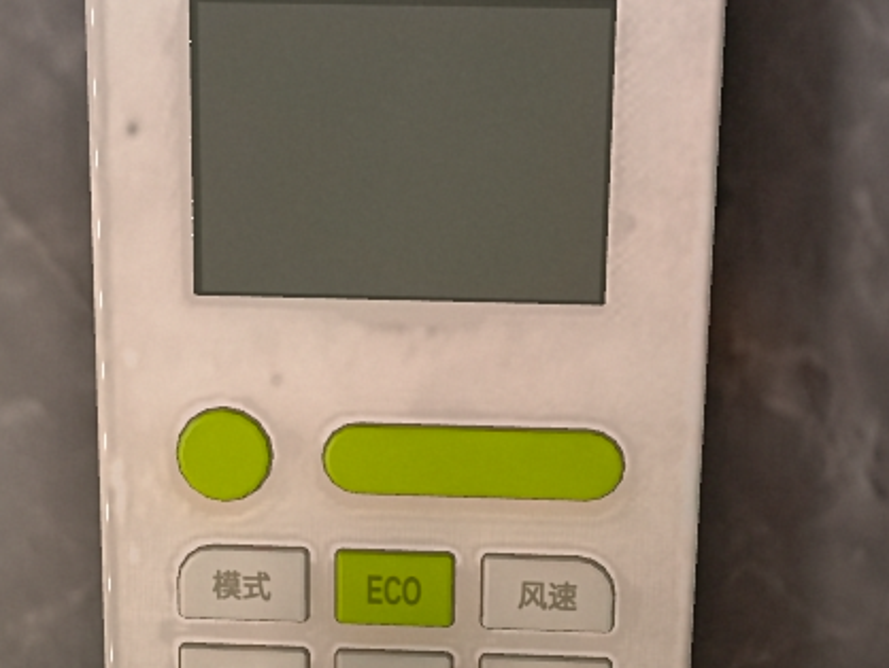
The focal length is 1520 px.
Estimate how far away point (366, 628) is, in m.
0.14
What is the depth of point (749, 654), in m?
0.16
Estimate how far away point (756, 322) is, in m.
0.15
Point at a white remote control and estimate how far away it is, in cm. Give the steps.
Location: (468, 201)
Endpoints: (98, 442), (701, 442)
Apparent span = 701 - 98 = 603 px
Physical span ≈ 5.4 cm
Distance = focal length × physical span / apparent span = 1520 × 5.4 / 603 = 13.6 cm
